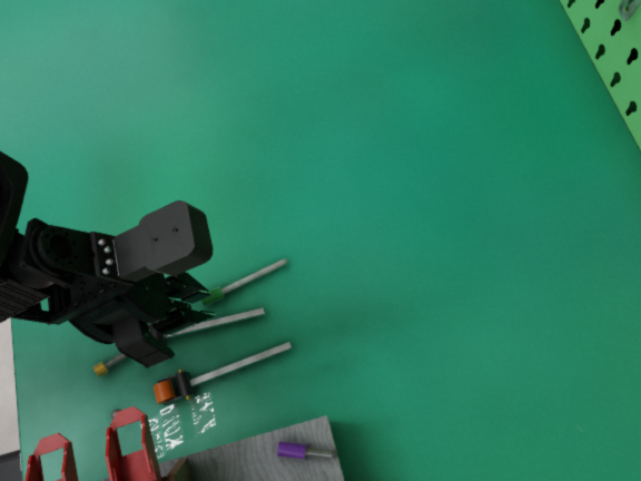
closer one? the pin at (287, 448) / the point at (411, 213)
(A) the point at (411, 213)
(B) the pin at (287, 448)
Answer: B
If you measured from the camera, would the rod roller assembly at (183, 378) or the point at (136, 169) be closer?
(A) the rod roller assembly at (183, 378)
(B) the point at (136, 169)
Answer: A
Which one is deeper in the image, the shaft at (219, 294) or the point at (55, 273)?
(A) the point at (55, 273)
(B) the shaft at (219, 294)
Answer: B
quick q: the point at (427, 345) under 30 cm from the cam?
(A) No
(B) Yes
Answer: A
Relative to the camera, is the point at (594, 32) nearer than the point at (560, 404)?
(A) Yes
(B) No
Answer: B
